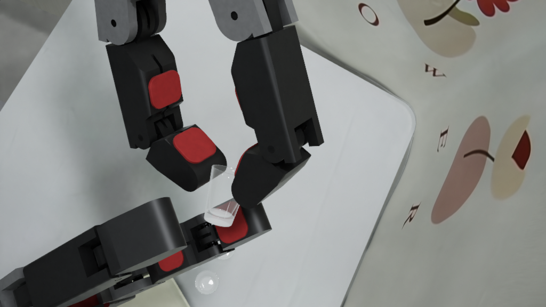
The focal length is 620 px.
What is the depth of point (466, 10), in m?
0.696
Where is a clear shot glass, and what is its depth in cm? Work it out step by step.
Pixel: (206, 281)
Opposite edges: (195, 282), (219, 282)
Apparent span = 219 - 195 = 24 px
True span ~ 3.3 cm
Depth = focal length * true span / apparent span = 620 * 3.3 / 24 = 85.2 cm
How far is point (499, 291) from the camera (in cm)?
50.6
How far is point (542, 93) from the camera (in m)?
0.589
